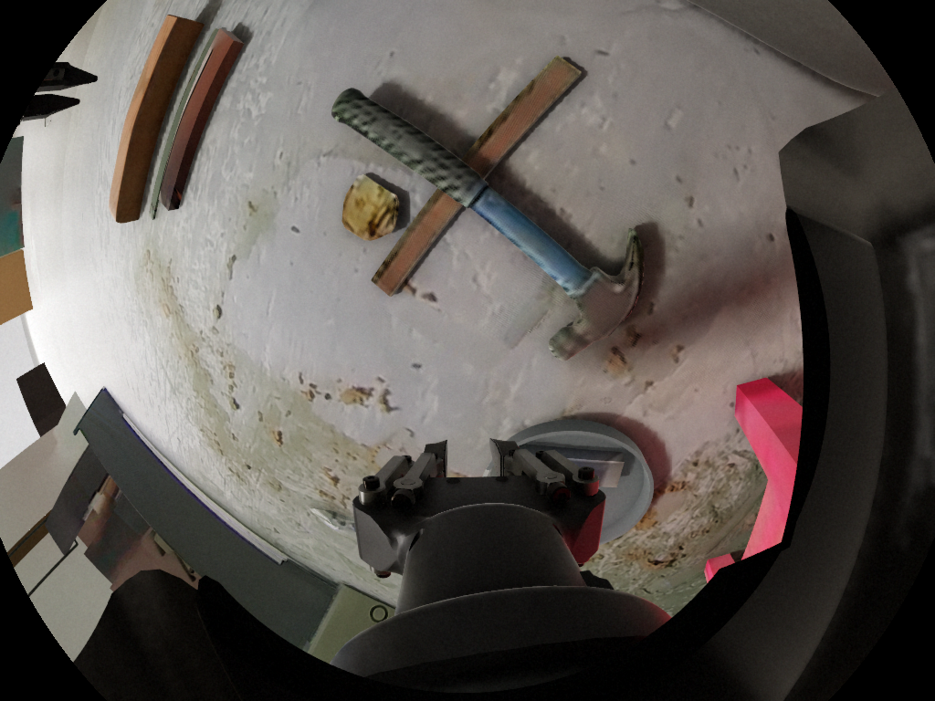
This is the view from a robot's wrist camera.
Input: To get the tool pointing straight at the yellow scrap @ (373, 207), which way do I go and by how much? (in cm)
Output: Left 7.5 centimetres, then up 17.7 centimetres.
Input: camera to pixel (724, 558) distance pls
(in cm)
Output: 32.0 centimetres.
Input: In the robot's wrist image, does the tool tip move up or down to aim at the reddish-brown batten @ (181, 161)?
Output: Up.
Input: pointing at pixel (724, 558): required horizontal and vertical move
(in cm)
Output: Right 35.2 centimetres, then down 22.2 centimetres.
Input: what's the side-to-side gap from the fingers to the reddish-brown batten @ (181, 161)
(in cm)
Output: Left 33.9 centimetres.
